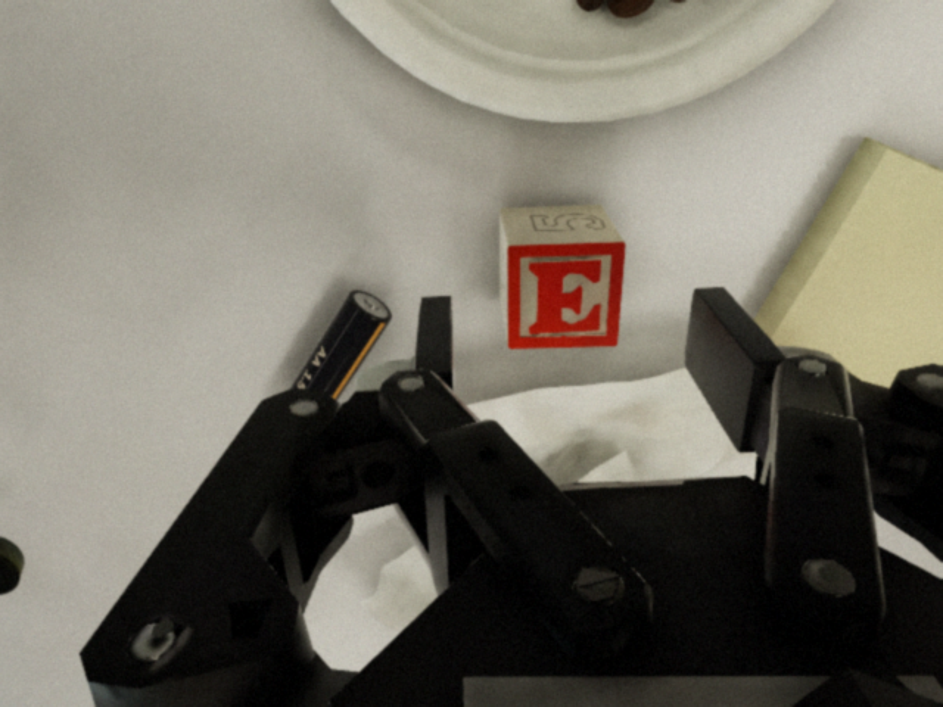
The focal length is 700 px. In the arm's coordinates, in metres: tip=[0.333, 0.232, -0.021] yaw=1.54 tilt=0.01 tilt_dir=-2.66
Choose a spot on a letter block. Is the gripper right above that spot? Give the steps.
Letter block: at (556, 308)
Going straight down, the gripper lands at: (562, 305)
Error right in the picture ≈ -0.002 m
Error up in the picture ≈ -0.001 m
Picture right, in the arm's axes = (cos(yaw), sin(yaw)) = (cos(1.54), sin(1.54)) = (0.031, 1.000)
Picture up, in the arm's axes = (-sin(yaw), cos(yaw)) = (-1.000, 0.031)
Move = error right × picture right + error up × picture up = -0.002 × (0.031, 1.000) + (-0.001) × (-1.000, 0.031) = (0.001, -0.002) m
New position = tip + move = (0.333, 0.232) + (0.001, -0.002) = (0.334, 0.230) m
Distance to move = √(0.001² + (-0.002)²) = 0.002 m
Lined up (within 0.02 m)? 0.002 < 0.02, so yes
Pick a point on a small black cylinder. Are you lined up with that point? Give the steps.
Small black cylinder: at (339, 339)
Going straight down, the gripper lands at: (562, 305)
Error right in the picture ≈ -0.063 m
Error up in the picture ≈ -0.016 m
Picture right, in the arm's axes = (cos(yaw), sin(yaw)) = (cos(1.54), sin(1.54)) = (0.031, 1.000)
Picture up, in the arm's axes = (-sin(yaw), cos(yaw)) = (-1.000, 0.031)
Move = error right × picture right + error up × picture up = -0.063 × (0.031, 1.000) + (-0.016) × (-1.000, 0.031) = (0.014, -0.063) m
New position = tip + move = (0.333, 0.232) + (0.014, -0.063) = (0.347, 0.169) m
Distance to move = √(0.014² + (-0.063)²) = 0.065 m
Lined up (within 0.02 m)? 0.065 ≥ 0.02, so no
